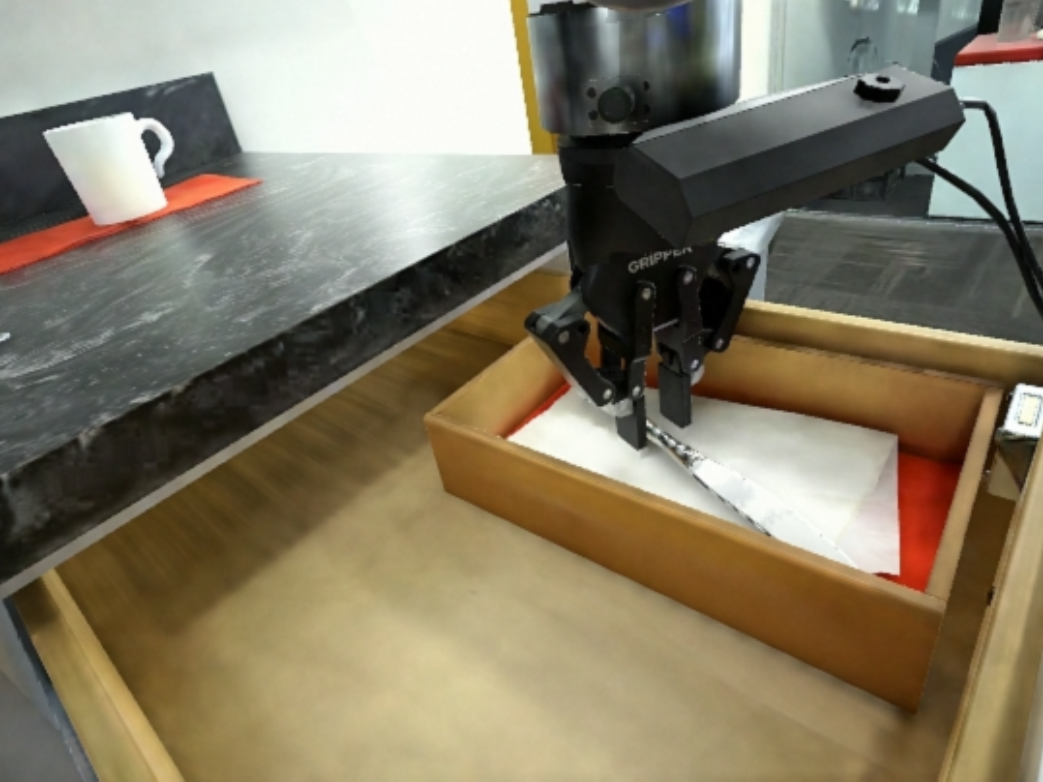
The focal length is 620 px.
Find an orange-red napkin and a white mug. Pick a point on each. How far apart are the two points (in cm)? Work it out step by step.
Orange-red napkin: pixel (223, 184), depth: about 63.5 cm
White mug: pixel (97, 179), depth: about 54.2 cm
Offset across the image: about 7.2 cm
Depth offset = 63.5 - 54.2 = 9.3 cm
Total distance = sqrt(offset across the image^2 + depth offset^2) = sqrt(7.2^2 + 9.3^2) = 11.8 cm
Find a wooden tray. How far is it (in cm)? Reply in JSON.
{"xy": [728, 558], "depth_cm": 25.9}
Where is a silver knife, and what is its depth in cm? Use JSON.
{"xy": [809, 539], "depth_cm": 29.6}
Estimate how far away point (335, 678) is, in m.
0.30
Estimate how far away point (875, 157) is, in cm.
21.7
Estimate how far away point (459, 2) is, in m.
1.07
